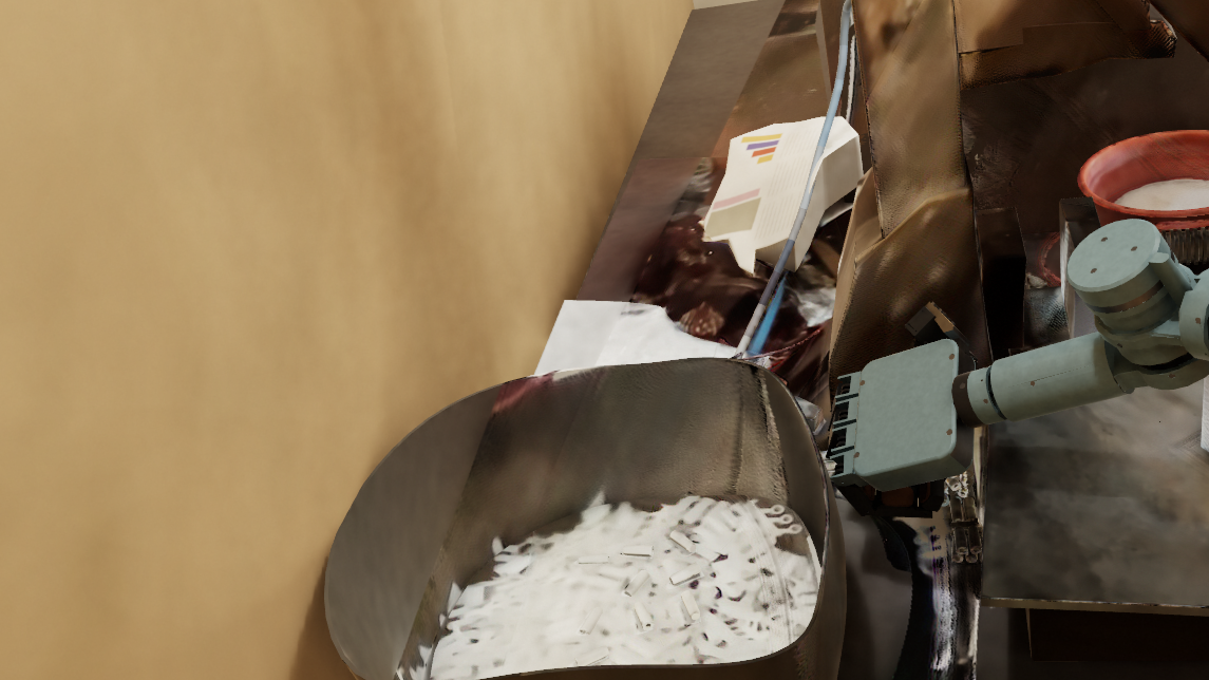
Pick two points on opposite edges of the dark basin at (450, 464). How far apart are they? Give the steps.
Real span ≈ 36.5 cm
Opposite edges: (328, 626), (845, 561)
Span in the image = √((845 - 328)² + (626 - 561)²) = 521 px
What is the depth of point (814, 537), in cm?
103.5
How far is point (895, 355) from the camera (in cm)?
99.3
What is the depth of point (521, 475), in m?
1.08
